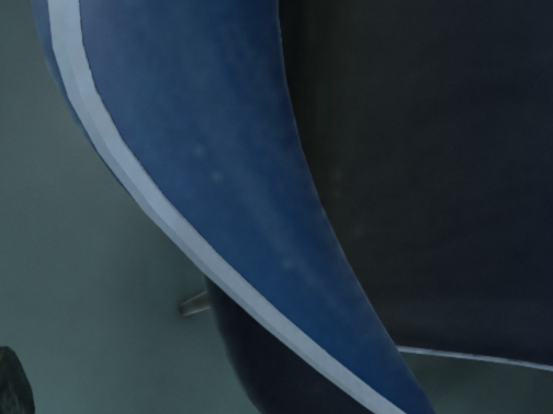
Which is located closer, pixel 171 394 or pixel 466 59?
pixel 466 59

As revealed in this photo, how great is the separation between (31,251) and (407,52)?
20.73 inches

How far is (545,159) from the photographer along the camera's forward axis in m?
0.569

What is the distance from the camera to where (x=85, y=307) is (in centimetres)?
94.7

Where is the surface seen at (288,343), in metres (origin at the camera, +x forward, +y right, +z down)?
(0.241, 0.003, 0.037)

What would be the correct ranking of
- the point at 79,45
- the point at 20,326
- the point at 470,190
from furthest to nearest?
the point at 20,326
the point at 470,190
the point at 79,45

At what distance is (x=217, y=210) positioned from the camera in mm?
214

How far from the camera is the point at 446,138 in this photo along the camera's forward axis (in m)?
0.569

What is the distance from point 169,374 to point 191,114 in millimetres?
767

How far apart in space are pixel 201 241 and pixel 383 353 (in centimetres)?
11.3

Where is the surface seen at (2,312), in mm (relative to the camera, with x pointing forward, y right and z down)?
(934, -284, 110)

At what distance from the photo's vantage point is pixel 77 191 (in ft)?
3.139

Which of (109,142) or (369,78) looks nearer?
(109,142)

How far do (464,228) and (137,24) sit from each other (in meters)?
0.401

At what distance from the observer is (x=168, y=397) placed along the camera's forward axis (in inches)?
37.46

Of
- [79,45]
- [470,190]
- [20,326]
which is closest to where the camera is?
[79,45]

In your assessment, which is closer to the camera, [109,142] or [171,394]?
[109,142]

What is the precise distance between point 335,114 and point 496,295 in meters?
0.155

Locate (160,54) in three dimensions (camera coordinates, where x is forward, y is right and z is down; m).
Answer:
(0.209, -0.027, -0.036)

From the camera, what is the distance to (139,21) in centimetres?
19.7

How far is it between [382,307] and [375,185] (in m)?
0.077

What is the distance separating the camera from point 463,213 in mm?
564

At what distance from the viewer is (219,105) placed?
0.250m
